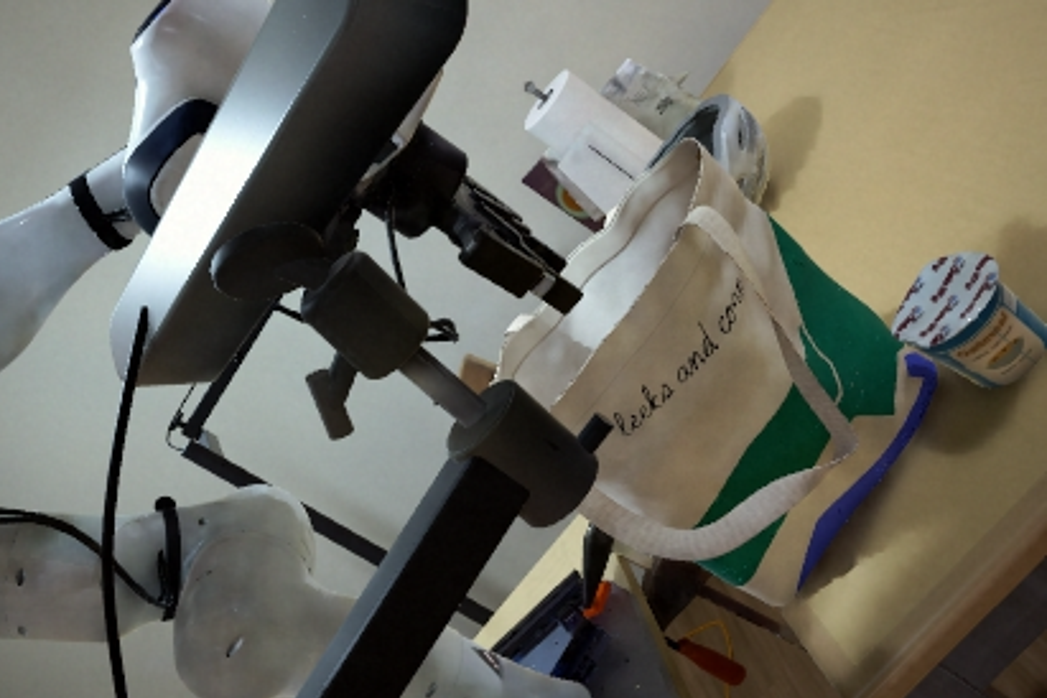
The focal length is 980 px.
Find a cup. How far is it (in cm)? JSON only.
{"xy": [1004, 342], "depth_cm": 81.4}
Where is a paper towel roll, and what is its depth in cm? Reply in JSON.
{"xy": [564, 131], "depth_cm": 164.8}
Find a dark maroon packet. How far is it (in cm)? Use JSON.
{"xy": [551, 187], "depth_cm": 191.0}
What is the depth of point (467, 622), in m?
2.38
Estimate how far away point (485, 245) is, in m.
0.66
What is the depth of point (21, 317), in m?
0.75
